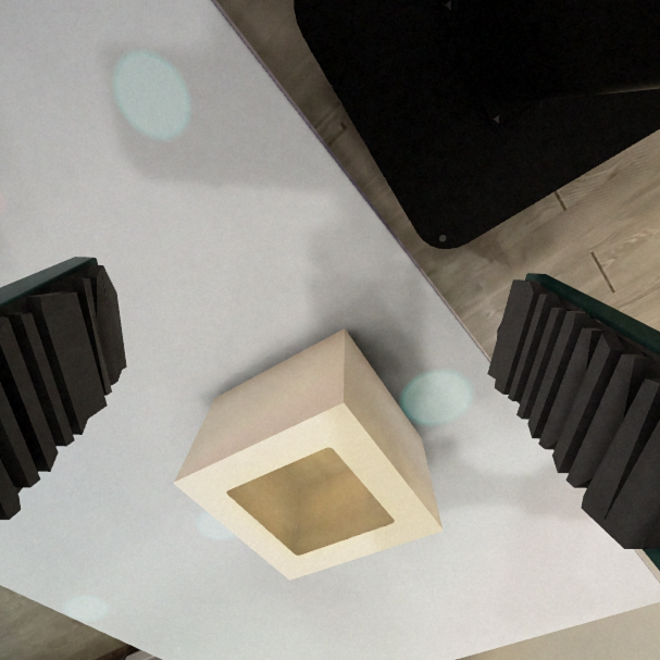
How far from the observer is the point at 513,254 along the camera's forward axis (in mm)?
1062

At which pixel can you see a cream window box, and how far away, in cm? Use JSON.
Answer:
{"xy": [315, 468], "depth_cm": 21.7}

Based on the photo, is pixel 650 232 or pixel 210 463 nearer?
pixel 210 463

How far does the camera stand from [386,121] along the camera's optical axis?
0.58 metres

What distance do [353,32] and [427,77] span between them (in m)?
0.12

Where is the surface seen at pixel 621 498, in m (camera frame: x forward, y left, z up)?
(0.048, -0.038, -0.022)

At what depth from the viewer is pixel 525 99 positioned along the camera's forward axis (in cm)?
46.8

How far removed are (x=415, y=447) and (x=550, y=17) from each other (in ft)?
1.28

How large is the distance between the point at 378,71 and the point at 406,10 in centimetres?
7.5

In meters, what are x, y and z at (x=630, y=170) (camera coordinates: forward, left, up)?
(0.946, -0.754, 0.401)

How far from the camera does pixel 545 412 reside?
0.07 metres

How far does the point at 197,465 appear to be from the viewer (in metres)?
0.23

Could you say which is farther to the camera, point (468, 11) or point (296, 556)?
point (468, 11)

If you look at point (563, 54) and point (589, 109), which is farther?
point (589, 109)

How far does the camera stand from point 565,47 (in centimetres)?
33.8

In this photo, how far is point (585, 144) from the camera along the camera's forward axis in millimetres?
583

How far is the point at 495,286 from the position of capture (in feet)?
3.64

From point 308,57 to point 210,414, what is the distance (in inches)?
35.57
